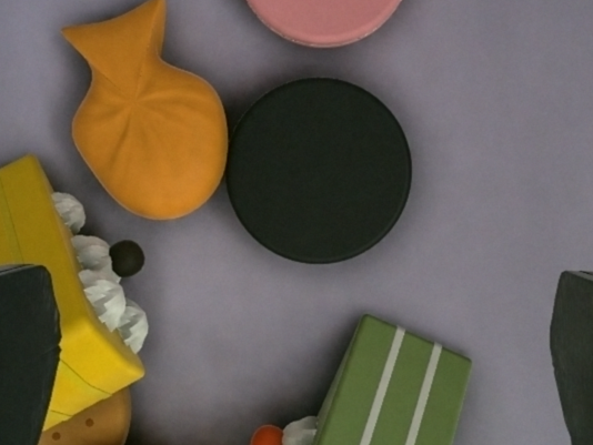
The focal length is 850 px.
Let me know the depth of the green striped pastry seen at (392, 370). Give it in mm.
215 mm

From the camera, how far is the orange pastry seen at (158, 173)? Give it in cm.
20.4 cm

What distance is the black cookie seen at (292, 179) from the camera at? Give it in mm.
210 mm

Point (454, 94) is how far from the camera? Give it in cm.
22.0 cm

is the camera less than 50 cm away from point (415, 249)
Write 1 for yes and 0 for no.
1

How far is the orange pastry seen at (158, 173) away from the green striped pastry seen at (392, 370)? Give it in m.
0.076 m

